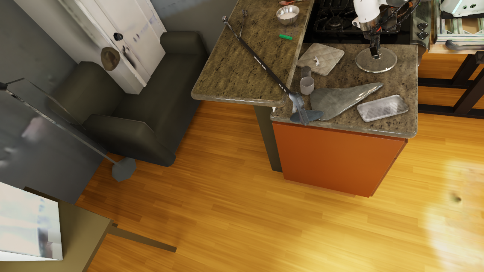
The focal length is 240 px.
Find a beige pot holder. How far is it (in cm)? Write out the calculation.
Location: (333, 57)
Edges: (304, 52), (336, 64)
Span in the image = √((336 − 304)² + (64 − 52)²) = 34 px
Real span ≈ 20.0 cm
Distance from the camera = focal length × real span / span in the image = 240 × 20.0 / 34 = 141.2 cm
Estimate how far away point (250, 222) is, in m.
1.908
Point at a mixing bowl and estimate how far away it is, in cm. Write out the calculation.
Location: (286, 18)
Edges: (280, 22), (296, 5)
Span in the image = √((296 − 280)² + (22 − 5)²) = 23 px
Real span ≈ 12.6 cm
Distance from the camera = focal length × real span / span in the image = 240 × 12.6 / 23 = 131.5 cm
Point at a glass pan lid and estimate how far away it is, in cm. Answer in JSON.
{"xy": [390, 59], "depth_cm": 121.9}
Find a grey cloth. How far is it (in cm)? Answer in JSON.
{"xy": [337, 98], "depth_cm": 117.5}
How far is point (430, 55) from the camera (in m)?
2.289
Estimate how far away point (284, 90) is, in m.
1.088
